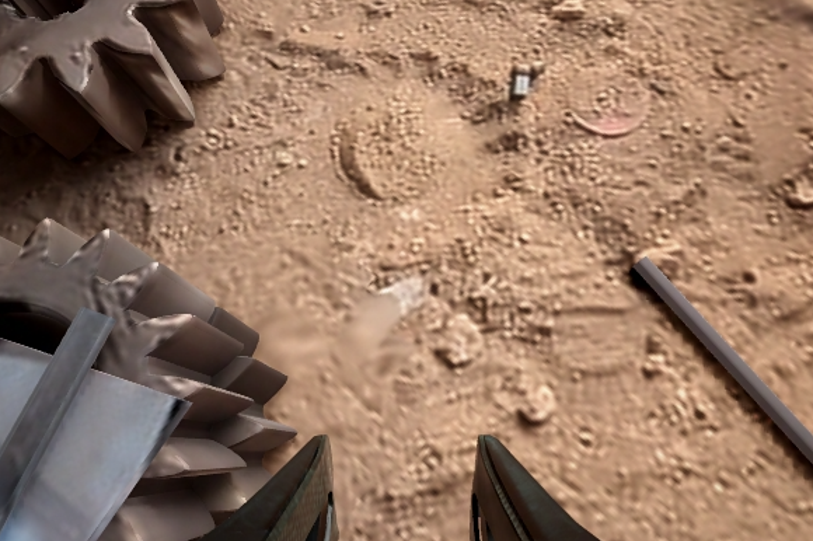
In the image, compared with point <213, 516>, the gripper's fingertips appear higher.
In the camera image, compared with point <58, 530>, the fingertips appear higher.
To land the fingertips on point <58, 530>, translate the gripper 0.115m to the left, 0.056m down and 0.024m forward.
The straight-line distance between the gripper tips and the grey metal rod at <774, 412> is 0.257m.
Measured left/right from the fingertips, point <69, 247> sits 0.150m to the left.
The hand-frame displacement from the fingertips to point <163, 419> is 0.085m to the left, 0.029m down and 0.048m forward.
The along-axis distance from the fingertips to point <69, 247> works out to 0.115m.
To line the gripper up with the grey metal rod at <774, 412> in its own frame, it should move 0.209m to the right and 0.086m down.
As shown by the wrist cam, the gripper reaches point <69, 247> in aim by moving up.
